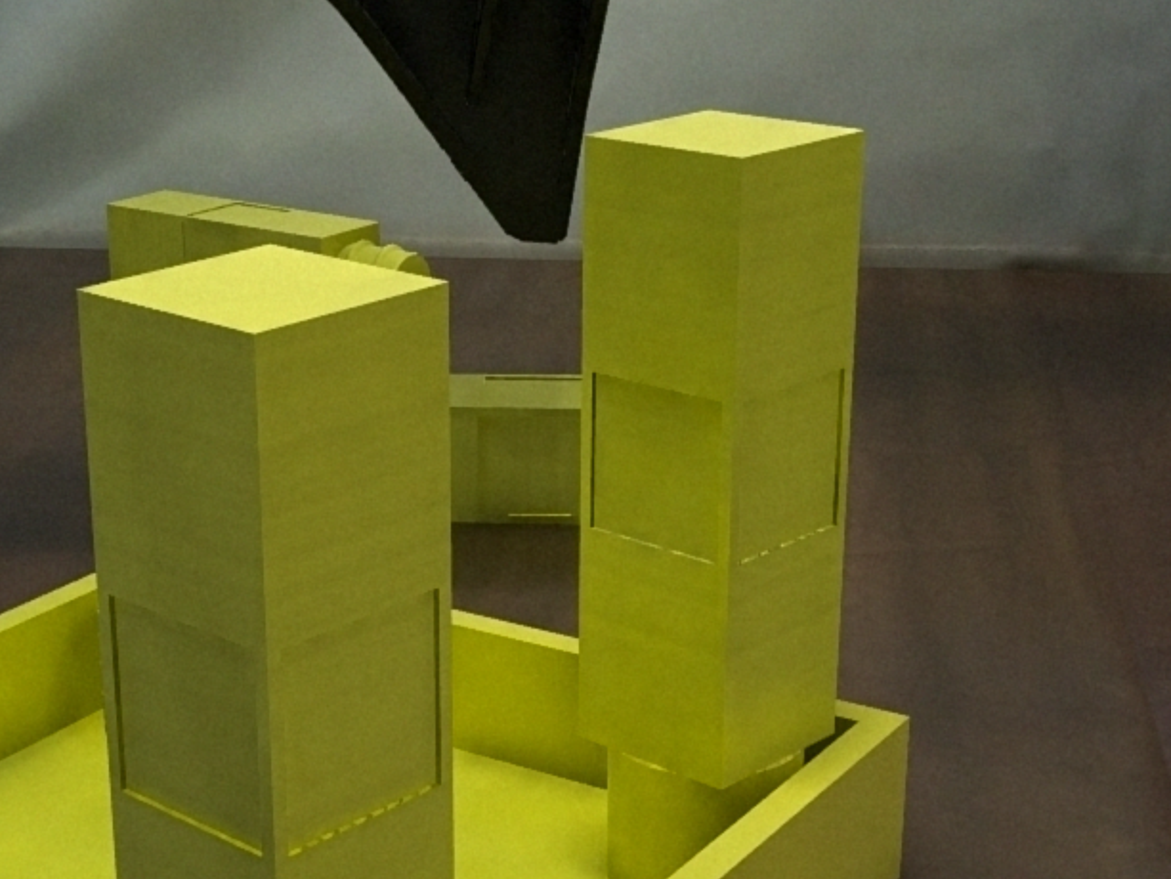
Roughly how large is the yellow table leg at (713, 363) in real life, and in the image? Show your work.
Actual size ≈ 10.3 cm
Endpoints: (692, 779), (726, 112)
Apparent size = √((726 − 692)² + (779 − 112)²) = 668 px
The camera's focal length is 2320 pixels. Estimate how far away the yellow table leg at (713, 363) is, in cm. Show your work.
Distance = focal length × actual size ÷ apparent size = 2320 × 10.3 ÷ 668 = 35.8 cm
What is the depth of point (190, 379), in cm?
25.2
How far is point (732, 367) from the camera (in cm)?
34.0
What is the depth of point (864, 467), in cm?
61.0
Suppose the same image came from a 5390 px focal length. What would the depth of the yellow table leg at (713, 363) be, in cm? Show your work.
Distance = focal length × actual size ÷ apparent size = 5390 × 10.3 ÷ 668 = 83.1 cm
